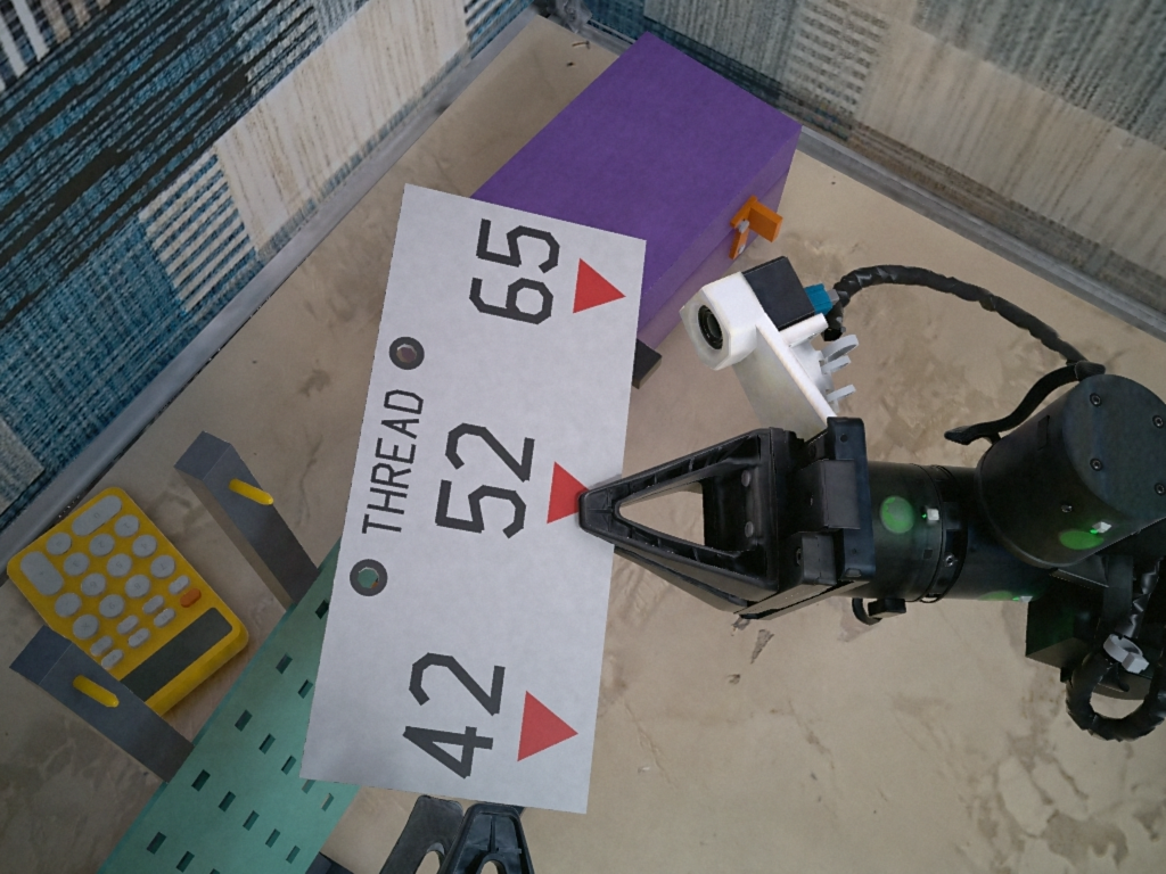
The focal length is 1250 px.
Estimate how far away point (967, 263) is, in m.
0.91
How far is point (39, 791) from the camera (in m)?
0.71
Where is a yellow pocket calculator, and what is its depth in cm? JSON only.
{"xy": [93, 603], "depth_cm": 75.1}
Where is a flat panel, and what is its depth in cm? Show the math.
Pixel: (542, 360)
Opposite edges: (442, 796), (545, 216)
Apparent size = sqrt((545 - 442)**2 + (796 - 216)**2) = 589 px
Actual size ~ 23.5 cm
Depth = focal length * actual size / apparent size = 1250 * 23.5 / 589 = 49.9 cm
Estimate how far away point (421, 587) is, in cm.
46.4
